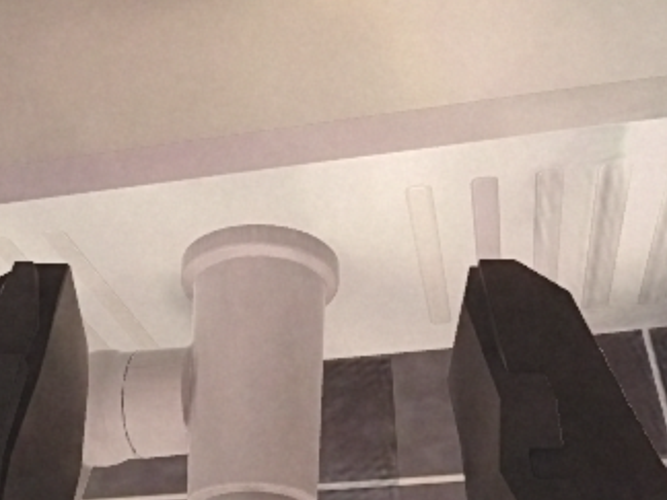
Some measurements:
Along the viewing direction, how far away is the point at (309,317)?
about 9.5 inches
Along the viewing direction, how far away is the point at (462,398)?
about 4.2 inches
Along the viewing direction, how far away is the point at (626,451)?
about 3.3 inches
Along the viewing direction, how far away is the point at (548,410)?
about 3.4 inches
